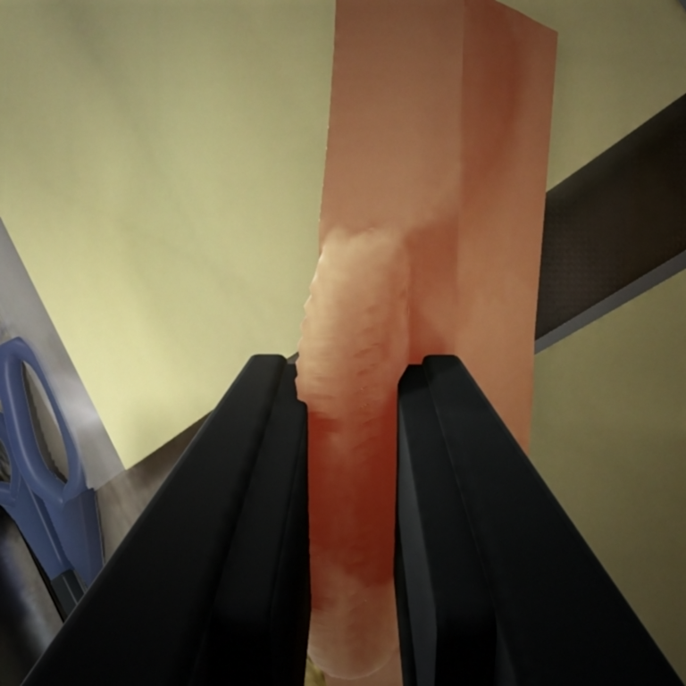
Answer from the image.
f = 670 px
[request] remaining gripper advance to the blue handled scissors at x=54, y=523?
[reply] 16.5 cm more.
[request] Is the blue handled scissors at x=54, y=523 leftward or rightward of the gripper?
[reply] Left.
